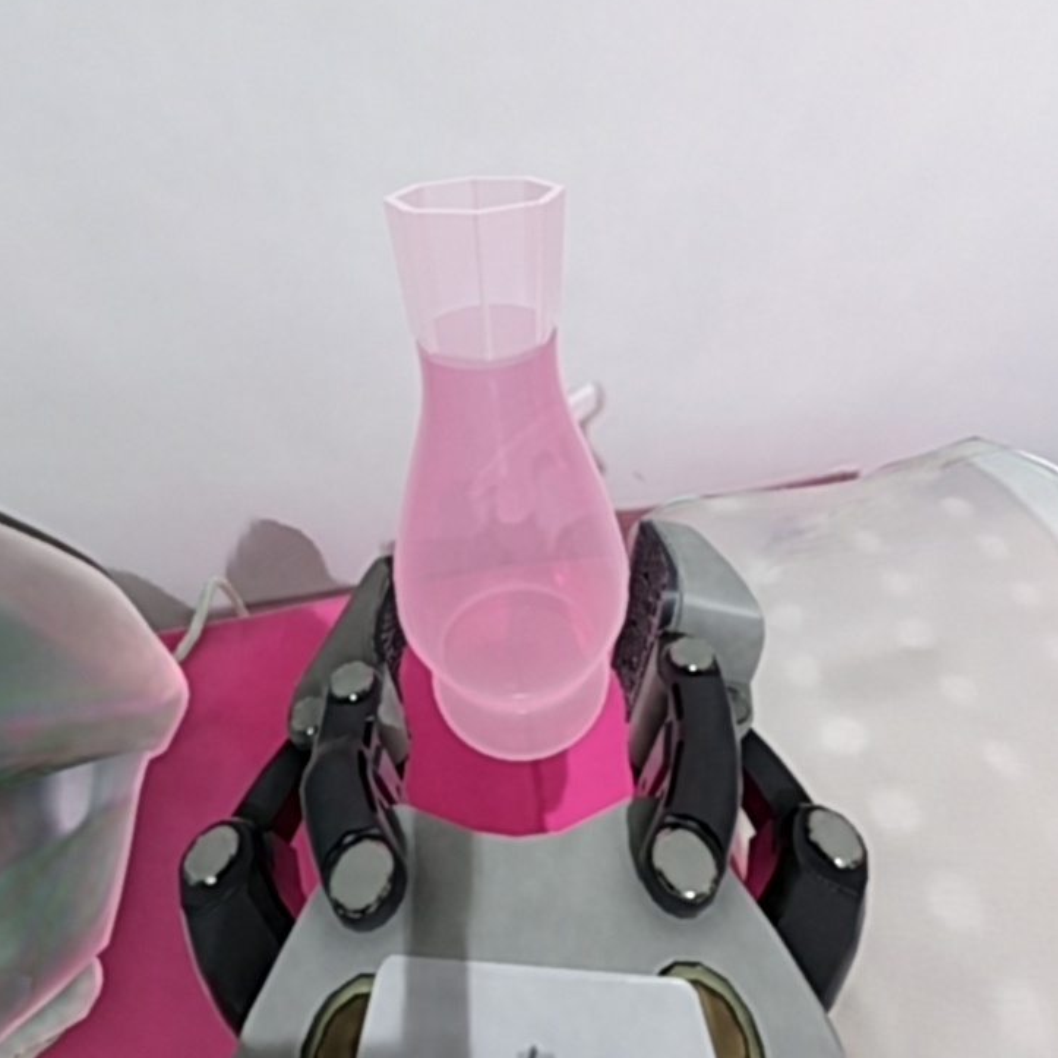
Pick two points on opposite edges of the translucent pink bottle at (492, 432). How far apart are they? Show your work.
Physical size ≈ 15.0 cm
Edges: (459, 178), (535, 757)
Apparent size = √((535 − 459)² + (757 − 178)²) = 584 px
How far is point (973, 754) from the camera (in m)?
0.15
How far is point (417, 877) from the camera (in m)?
0.06
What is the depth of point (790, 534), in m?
0.21
